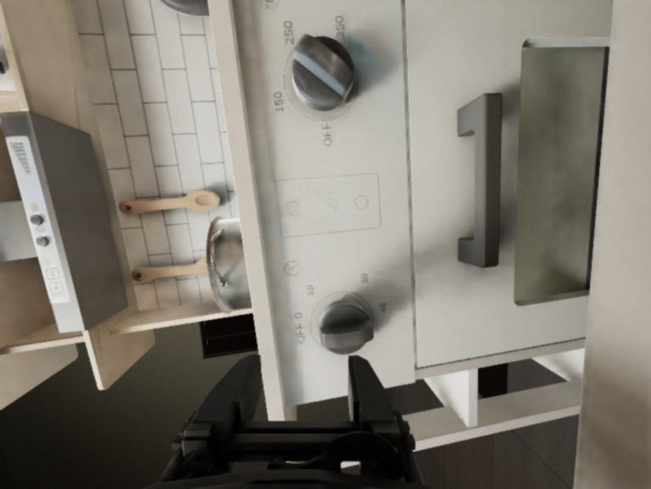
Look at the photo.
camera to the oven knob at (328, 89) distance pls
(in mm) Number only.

150

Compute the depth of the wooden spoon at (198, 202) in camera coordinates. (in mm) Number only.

386

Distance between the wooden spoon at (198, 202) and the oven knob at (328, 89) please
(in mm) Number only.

319

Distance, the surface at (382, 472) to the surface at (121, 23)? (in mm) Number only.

602

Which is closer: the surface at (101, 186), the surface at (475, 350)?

surface at (475, 350)

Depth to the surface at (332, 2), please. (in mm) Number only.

155

